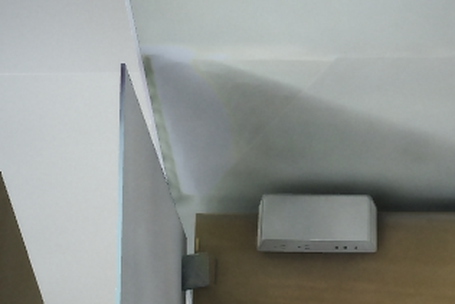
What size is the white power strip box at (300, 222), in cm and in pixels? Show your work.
Real span ≈ 19.0 cm
Edges: (258, 222), (376, 222)
Span in pixels = 376 − 258 = 118 px
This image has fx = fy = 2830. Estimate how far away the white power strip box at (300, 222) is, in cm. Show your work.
Depth = focal length × real span / span in pixels = 2830 × 19.0 / 118 = 455.7 cm
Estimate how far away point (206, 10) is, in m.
4.001
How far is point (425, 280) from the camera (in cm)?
451.0
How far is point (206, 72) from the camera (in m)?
4.175
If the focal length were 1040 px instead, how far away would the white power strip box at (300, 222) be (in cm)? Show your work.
Depth = focal length × real span / span in pixels = 1040 × 19.0 / 118 = 167.5 cm
